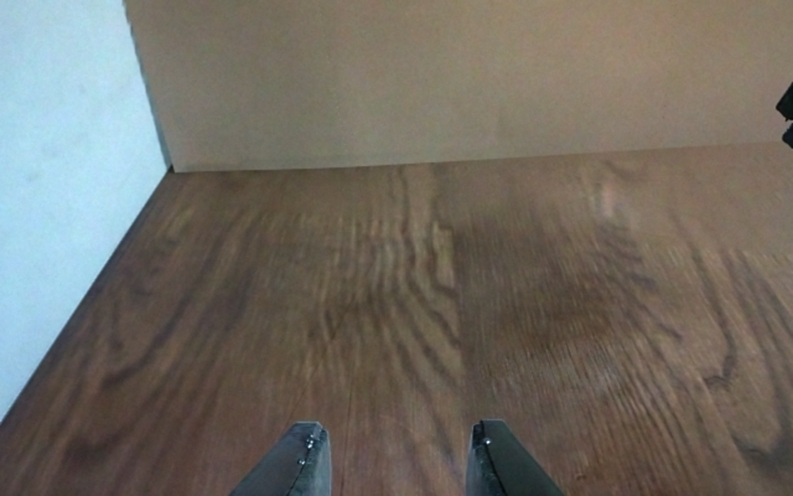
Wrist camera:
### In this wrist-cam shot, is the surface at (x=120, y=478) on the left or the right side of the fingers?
left

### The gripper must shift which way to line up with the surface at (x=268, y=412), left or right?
left

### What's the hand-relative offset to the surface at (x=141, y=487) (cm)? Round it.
17 cm to the left, 29 cm down, 25 cm forward

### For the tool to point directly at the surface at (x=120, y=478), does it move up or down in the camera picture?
down

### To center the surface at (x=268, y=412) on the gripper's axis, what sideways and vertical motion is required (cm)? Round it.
9 cm to the left, 27 cm down

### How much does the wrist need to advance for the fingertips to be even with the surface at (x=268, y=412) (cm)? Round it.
32 cm

